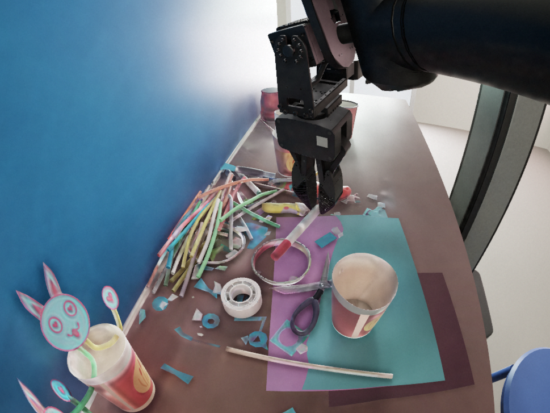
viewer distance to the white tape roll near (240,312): 345 mm
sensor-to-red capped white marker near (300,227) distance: 415 mm
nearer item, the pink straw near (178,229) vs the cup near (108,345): The cup
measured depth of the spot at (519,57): 100 mm
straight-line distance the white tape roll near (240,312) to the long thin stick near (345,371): 145 mm
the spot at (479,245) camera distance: 588 mm
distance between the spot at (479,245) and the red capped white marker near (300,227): 495 mm
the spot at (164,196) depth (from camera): 428 mm
